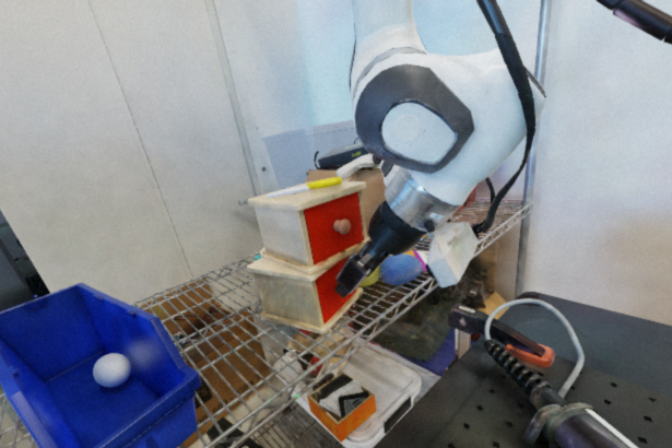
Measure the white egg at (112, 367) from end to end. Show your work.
Physical span ≈ 4.7 cm
Endpoints: (112, 353), (112, 386)
Span in pixels = 386 - 353 = 33 px
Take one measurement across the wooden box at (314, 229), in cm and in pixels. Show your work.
Physical span ≈ 18.5 cm
Endpoints: (262, 238), (364, 222)
Span in pixels = sqrt((364 - 262)^2 + (238 - 222)^2) = 103 px
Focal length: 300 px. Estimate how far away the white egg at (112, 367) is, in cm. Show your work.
Distance = focal length * physical span / span in pixels = 300 * 4.7 / 33 = 42.7 cm
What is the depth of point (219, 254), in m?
1.493
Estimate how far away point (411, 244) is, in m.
0.405
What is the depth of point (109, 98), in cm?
110.3
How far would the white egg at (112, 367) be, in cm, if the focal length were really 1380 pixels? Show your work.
Distance = focal length * physical span / span in pixels = 1380 * 4.7 / 33 = 196.5 cm
